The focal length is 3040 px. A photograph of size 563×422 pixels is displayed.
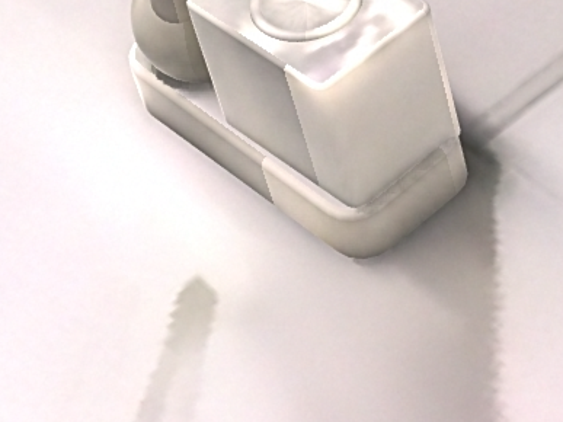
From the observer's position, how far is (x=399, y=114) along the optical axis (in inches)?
68.80

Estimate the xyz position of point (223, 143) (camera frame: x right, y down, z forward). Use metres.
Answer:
(-0.035, -0.041, 1.837)

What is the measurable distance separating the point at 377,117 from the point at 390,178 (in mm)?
52

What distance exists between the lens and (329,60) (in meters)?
1.703

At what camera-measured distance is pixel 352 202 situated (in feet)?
5.798

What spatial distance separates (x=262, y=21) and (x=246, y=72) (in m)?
0.038

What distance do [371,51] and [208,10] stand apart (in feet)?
0.346

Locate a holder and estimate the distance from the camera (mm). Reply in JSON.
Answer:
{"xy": [277, 25], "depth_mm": 1728}

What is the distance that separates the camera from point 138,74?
187.7 centimetres

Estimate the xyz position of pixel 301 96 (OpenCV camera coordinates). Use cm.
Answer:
(1.1, -6.4, 171.4)

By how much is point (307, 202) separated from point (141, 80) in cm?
15.4

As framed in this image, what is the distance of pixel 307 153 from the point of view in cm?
176.5

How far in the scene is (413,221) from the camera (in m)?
1.800

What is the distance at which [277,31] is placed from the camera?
1722 mm

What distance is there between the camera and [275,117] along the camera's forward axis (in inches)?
69.50
